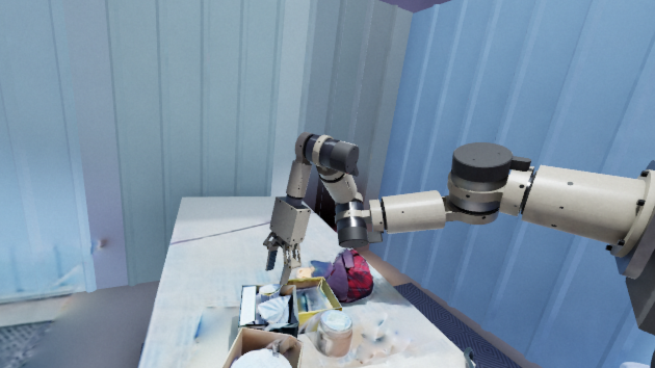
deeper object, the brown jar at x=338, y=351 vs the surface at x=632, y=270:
The brown jar at x=338, y=351
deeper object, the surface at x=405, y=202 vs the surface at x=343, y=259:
The surface at x=343, y=259
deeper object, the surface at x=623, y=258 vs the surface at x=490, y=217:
The surface at x=490, y=217
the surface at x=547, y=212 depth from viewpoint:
52.8 centimeters
